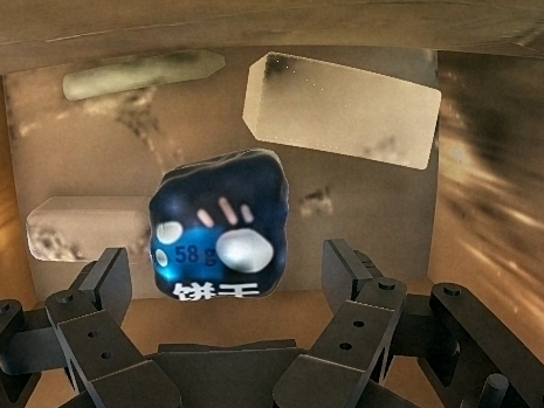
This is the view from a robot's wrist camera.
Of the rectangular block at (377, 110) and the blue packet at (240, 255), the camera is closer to the rectangular block.
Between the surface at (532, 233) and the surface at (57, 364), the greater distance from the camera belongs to the surface at (532, 233).
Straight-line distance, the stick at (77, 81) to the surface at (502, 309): 8.1 in.
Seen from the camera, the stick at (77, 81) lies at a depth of 6.3 in.
